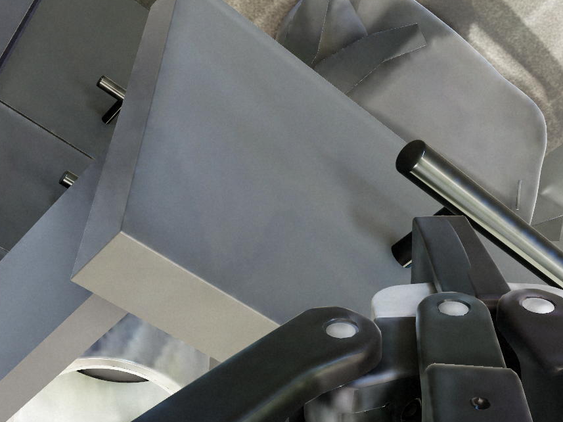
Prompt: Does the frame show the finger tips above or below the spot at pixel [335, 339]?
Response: Above.

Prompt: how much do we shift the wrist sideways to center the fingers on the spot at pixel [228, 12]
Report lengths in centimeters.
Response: 5.3 centimeters to the left.

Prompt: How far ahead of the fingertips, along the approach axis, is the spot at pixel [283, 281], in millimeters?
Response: Approx. 29 millimeters.

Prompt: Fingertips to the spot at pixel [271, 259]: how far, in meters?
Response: Approx. 0.052 meters.

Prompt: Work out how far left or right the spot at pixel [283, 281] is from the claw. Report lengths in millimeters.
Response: 33 millimeters to the left.

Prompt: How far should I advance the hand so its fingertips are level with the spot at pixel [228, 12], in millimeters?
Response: Approx. 136 millimeters.

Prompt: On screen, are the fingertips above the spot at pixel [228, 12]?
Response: No.

